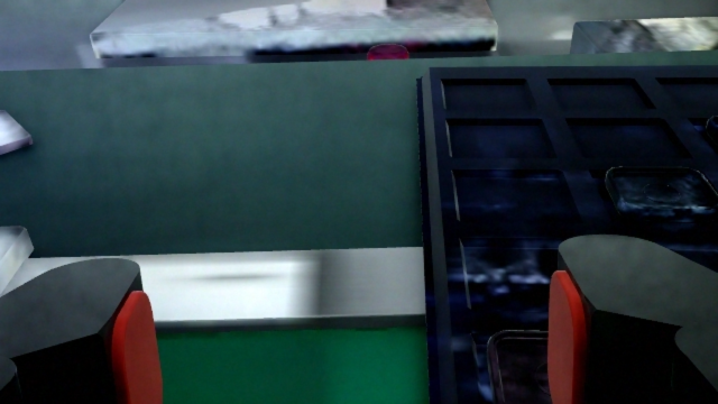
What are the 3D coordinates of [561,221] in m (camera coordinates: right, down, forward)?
(0.098, 0.010, 0.318)

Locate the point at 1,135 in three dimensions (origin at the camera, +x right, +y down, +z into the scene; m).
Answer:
(-0.232, -0.043, 0.425)

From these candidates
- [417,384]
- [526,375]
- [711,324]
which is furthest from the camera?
[417,384]

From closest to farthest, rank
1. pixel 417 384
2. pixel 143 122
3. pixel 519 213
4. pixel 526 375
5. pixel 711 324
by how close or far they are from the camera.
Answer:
pixel 711 324
pixel 526 375
pixel 417 384
pixel 519 213
pixel 143 122

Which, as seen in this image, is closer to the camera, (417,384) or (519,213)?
(417,384)

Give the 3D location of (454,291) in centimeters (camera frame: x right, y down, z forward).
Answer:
(4.0, 3.7, 27.2)

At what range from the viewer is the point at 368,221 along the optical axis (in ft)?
1.128

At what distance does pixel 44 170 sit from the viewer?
0.399m

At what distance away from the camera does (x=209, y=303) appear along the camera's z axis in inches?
11.48

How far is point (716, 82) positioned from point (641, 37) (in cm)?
58.1

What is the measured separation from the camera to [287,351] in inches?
10.87

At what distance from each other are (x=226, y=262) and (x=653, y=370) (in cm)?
22.6

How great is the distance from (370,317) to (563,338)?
14.6 centimetres

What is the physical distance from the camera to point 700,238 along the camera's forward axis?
0.297 m

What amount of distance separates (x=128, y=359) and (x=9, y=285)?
20.5 centimetres

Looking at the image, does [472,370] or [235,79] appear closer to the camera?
[472,370]

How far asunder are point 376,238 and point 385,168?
69 millimetres

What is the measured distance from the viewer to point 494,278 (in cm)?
28.4

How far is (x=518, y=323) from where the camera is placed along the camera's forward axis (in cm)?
25.5

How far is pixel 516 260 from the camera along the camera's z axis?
0.294 m

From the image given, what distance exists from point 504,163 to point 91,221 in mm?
226

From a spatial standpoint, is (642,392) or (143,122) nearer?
(642,392)

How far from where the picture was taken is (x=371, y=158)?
0.399m
